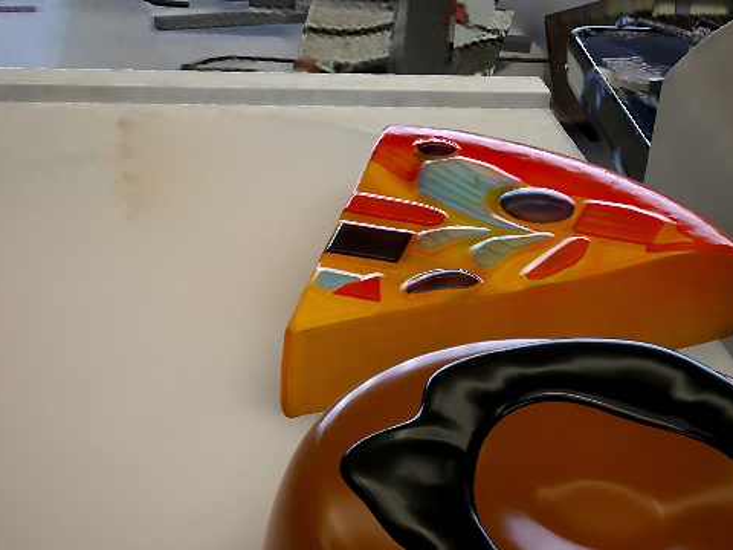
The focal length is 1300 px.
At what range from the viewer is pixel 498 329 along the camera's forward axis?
16.9cm

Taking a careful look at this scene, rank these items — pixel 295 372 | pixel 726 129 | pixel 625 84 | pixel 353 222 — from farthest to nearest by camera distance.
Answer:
1. pixel 625 84
2. pixel 726 129
3. pixel 353 222
4. pixel 295 372

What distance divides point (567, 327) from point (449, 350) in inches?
1.82

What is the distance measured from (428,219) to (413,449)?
72 millimetres

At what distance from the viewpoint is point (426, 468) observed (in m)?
0.111

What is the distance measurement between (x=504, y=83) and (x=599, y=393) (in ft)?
0.497

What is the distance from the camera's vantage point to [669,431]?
0.399ft

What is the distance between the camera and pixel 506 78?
269mm

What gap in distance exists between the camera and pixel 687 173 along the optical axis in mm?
255

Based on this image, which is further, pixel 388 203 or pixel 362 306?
pixel 388 203

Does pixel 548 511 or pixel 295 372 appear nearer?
pixel 548 511

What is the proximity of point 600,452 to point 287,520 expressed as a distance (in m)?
0.031

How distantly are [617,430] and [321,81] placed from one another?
15.1 centimetres

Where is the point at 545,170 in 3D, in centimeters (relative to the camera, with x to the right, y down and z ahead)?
(2.7, -1.6, 19.6)

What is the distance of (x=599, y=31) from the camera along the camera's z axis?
3.001 feet

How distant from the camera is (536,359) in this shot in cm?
12.7

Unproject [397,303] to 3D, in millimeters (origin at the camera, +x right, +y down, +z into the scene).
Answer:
(4, 4, 162)

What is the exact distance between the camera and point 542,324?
17.1 cm

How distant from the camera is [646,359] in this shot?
0.129m

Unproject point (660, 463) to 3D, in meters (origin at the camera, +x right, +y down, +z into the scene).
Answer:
(0.027, 0.017, 0.119)

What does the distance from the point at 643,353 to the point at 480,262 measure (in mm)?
45

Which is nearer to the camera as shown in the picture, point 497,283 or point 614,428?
point 614,428

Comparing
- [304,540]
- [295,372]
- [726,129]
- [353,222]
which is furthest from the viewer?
[726,129]
